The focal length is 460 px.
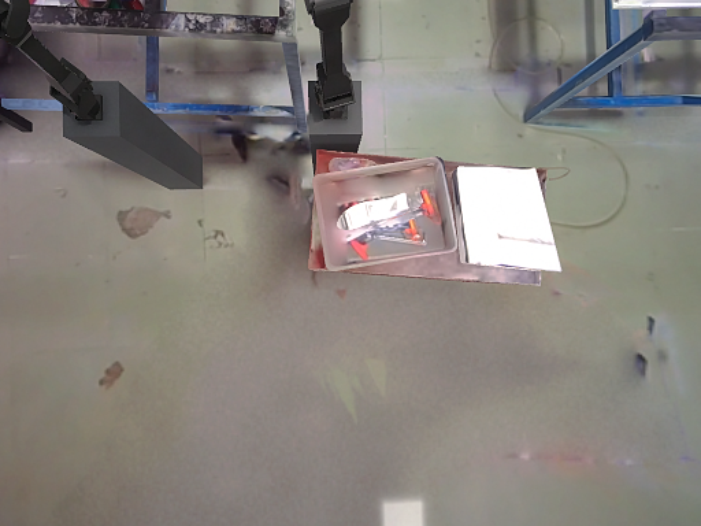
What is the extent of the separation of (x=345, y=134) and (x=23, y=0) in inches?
27.47

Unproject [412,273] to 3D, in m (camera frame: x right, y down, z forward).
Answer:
(0.183, 0.030, 1.339)

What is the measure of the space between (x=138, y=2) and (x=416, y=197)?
927 millimetres

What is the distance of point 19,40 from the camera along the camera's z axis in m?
0.819

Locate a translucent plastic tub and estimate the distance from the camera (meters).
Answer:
[437,236], 1.342 meters

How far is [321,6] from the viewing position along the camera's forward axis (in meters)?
0.807

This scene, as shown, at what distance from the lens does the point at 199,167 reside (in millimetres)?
1908

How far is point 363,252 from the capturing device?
1330mm

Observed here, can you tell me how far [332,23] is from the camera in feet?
2.822

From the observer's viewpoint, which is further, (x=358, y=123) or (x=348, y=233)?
(x=348, y=233)

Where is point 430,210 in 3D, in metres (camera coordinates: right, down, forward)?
(0.231, -0.152, 1.320)

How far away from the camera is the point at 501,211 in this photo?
4.216 ft

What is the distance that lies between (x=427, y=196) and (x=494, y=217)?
7.73 inches

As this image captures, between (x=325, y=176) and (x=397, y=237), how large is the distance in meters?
0.277

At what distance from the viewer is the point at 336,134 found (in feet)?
3.937

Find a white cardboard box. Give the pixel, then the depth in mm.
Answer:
[497, 228], 1284 mm

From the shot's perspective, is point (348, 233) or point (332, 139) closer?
point (332, 139)

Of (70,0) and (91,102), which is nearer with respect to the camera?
(91,102)

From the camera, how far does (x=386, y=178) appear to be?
4.394 feet
